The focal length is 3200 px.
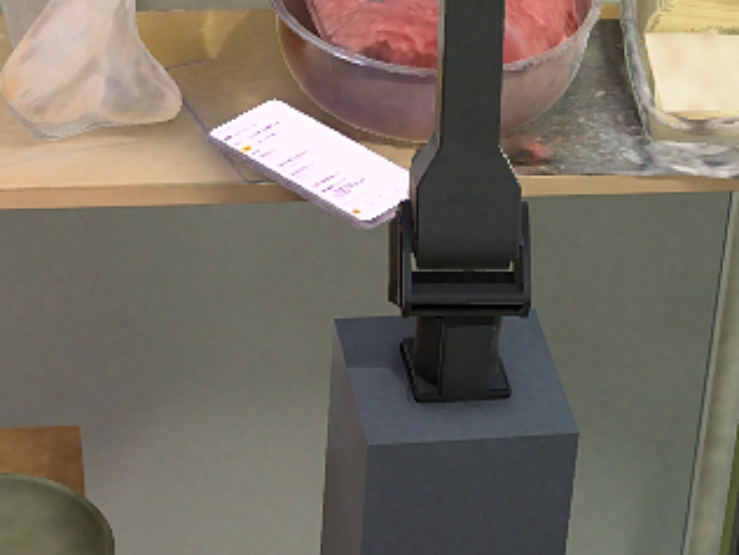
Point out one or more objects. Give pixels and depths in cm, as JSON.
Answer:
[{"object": "crumpled clear bag", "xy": [85, 1], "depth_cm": 227.9}, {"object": "phone", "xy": [291, 144], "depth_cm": 233.9}]

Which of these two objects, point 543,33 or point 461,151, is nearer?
point 461,151

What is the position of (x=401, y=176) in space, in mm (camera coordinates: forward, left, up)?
(2311, -23, 73)

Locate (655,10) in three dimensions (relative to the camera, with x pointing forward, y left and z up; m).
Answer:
(2.410, -0.215, 0.200)

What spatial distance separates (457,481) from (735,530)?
0.792 meters

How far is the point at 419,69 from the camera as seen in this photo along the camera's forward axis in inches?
90.15

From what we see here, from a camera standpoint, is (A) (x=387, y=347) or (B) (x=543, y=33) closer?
(A) (x=387, y=347)

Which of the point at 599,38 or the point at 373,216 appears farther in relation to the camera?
the point at 599,38

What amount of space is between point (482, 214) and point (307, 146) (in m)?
0.304

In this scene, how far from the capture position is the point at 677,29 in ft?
7.938

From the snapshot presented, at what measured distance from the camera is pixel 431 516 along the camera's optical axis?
211.4cm

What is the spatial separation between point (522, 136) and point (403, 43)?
132 mm

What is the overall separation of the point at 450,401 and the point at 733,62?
44.2 cm

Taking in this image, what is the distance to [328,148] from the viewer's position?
2337 millimetres

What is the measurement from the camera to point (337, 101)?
2.339 meters

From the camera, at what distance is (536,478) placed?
2.110m

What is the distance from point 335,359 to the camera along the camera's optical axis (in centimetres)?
218.4

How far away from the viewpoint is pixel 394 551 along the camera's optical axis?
212.6 centimetres
